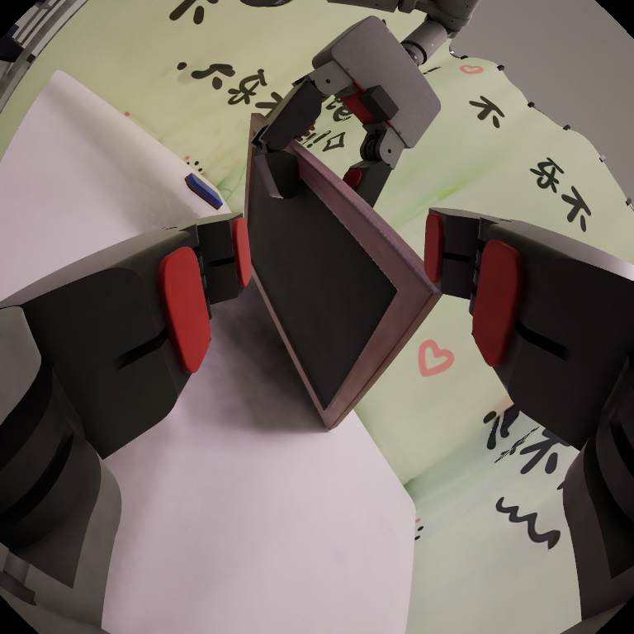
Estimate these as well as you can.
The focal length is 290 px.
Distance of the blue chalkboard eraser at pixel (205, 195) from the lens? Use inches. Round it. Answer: 23 in
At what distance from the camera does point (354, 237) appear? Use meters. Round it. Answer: 0.23 m
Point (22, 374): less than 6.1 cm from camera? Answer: yes
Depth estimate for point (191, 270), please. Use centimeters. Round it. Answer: 8 cm
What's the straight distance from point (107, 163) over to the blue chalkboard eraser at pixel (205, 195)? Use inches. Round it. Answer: 12 in
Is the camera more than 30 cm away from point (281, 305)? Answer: yes
